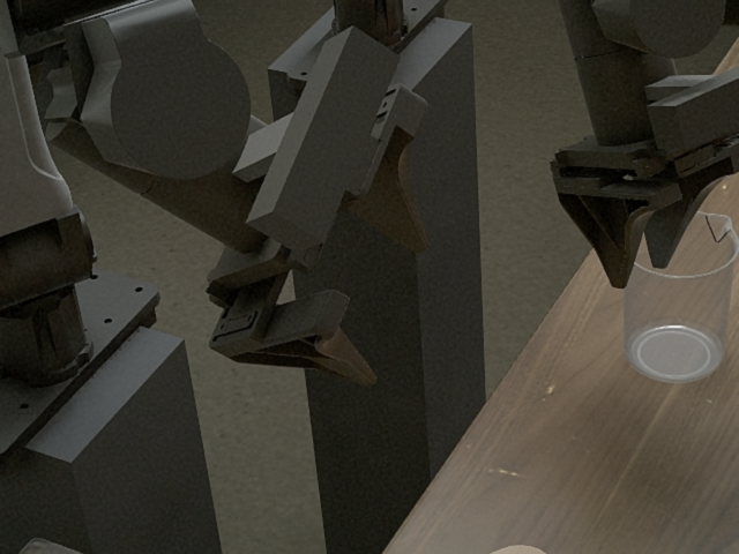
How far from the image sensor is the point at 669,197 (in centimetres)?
95.3

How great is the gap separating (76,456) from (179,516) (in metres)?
0.17

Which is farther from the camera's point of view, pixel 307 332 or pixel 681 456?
pixel 681 456

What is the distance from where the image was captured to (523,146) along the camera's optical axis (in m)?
2.95

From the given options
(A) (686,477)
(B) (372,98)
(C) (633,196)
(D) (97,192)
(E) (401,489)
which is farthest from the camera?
(D) (97,192)

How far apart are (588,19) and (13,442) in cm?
46.4

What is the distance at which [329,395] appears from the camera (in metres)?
1.71

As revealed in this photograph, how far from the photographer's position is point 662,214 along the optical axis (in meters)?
1.05

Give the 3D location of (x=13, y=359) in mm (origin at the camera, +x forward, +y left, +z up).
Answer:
(1126, 244, -56)

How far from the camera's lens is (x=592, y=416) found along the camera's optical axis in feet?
3.57

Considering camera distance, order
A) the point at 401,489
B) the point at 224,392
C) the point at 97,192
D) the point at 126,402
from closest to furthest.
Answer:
the point at 126,402, the point at 401,489, the point at 224,392, the point at 97,192

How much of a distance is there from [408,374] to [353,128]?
97.8 cm

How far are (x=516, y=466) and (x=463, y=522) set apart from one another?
5.9cm

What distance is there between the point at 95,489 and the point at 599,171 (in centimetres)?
40.7

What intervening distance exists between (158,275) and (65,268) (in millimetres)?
1657

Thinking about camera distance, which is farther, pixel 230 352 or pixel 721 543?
pixel 721 543

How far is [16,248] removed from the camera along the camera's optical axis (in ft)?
3.44

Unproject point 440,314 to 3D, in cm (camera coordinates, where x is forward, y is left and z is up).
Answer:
(162.9, -7.0, -3.7)

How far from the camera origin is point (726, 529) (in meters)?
1.00

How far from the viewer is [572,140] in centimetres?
295.6

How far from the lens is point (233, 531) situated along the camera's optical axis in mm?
2235

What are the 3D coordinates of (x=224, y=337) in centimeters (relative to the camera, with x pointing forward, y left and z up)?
(77.9, 6.9, -2.9)

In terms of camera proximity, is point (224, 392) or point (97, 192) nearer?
point (224, 392)
